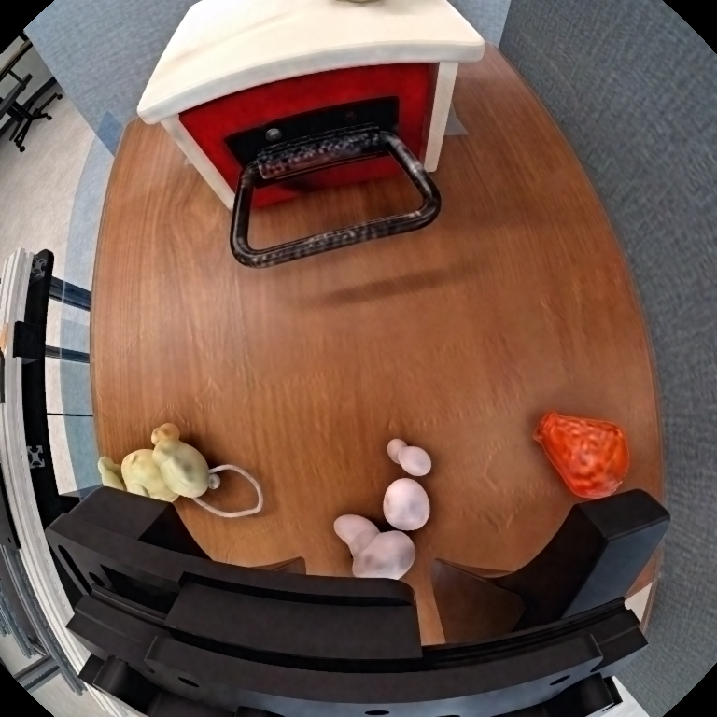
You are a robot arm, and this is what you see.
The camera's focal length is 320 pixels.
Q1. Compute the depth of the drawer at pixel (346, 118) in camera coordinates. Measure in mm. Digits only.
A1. 123

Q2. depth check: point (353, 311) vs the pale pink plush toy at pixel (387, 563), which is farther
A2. point (353, 311)

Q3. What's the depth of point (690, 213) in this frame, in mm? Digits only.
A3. 101

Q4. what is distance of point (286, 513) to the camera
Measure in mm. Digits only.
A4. 161

